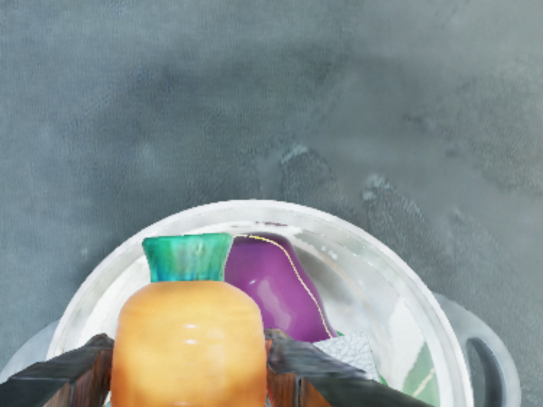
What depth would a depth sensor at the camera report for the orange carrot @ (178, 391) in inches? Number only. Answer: 3.6
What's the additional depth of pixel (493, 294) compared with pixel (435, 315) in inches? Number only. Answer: 2.5
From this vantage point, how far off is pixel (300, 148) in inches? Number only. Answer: 7.9
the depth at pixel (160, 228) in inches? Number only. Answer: 5.3
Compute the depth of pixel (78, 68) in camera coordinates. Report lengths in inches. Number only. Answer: 7.6
